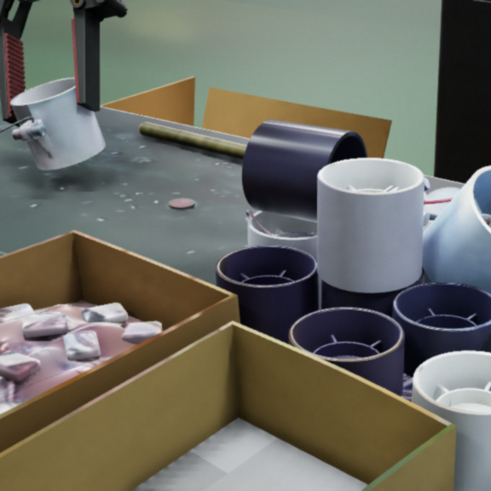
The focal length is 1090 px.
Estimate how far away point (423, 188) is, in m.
0.569
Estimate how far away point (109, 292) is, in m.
0.626
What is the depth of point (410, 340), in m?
0.543
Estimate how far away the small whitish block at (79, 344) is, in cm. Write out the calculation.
Actual size ≈ 1.7 cm
Edges: (64, 347), (98, 342)
Apparent size = √((98 − 64)² + (347 − 342)²) = 34 px
Depth = focal length × actual size ÷ apparent size = 1090 × 1.7 ÷ 34 = 54.5 cm
